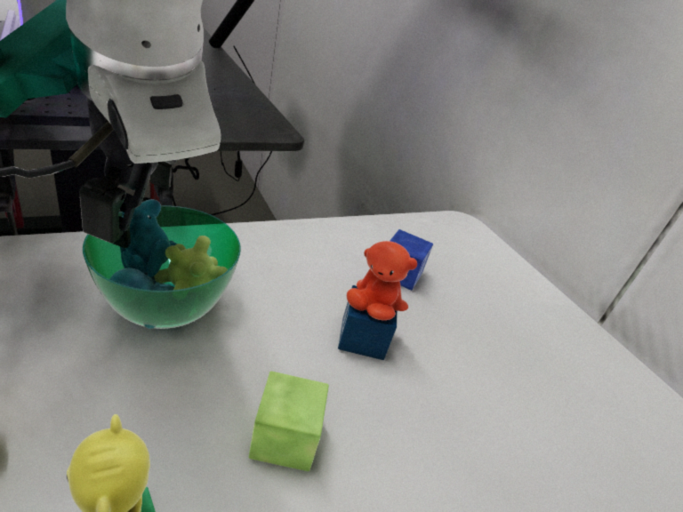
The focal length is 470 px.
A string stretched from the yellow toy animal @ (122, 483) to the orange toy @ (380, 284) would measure 31.0 cm.
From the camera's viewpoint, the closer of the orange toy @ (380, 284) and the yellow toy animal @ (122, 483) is the yellow toy animal.
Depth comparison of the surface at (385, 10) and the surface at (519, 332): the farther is the surface at (385, 10).
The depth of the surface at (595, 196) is 66.9 cm.
